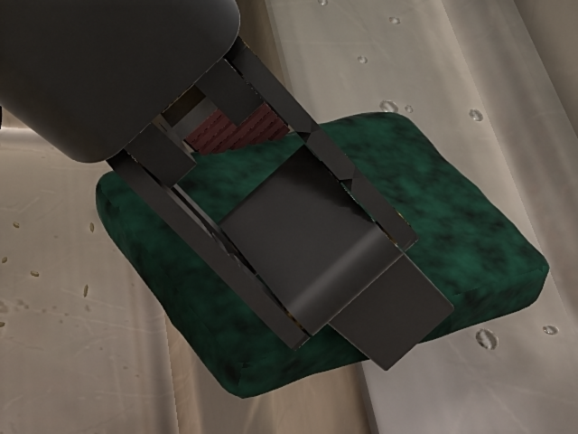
Give the depth of the point at <571, 212> relative to the camera.
1) 290 mm
2) 527 mm
2)

What depth would a depth sensor at the camera report for the point at <314, 69>?
1) 3395 mm
2) 1043 mm
3) 1882 mm
4) 578 mm
4)

What distance is the point at <373, 338> from the camera at?
1) 181 mm
2) 88 mm
3) 371 mm
3)

Compared with the point at <284, 354>, is the point at <379, 43> closer to the camera?
1) Yes
2) No
2)

Say the depth of the point at <397, 191>.
1) 226 mm
2) 418 mm
3) 773 mm
2)

Please tell me the depth of the point at <176, 300> as seen from the camera.
1) 375 mm
2) 266 mm
1)

